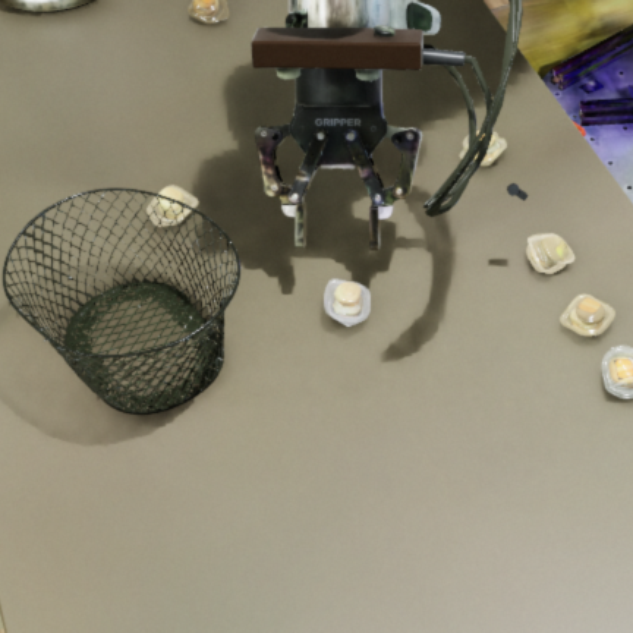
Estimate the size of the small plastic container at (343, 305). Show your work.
True size ≈ 4.3 cm
Edge pixels: (325, 290), (368, 312)
Apparent size = √((368 − 325)² + (312 − 290)²) = 48 px
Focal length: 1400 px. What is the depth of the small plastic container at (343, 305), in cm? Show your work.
Distance from the camera = focal length × true size / apparent size = 1400 × 4.3 / 48 = 125.4 cm
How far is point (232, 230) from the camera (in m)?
1.31
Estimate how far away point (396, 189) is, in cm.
118.2
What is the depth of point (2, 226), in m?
1.33
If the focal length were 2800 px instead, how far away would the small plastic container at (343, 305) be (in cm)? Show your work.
Distance from the camera = focal length × true size / apparent size = 2800 × 4.3 / 48 = 250.8 cm
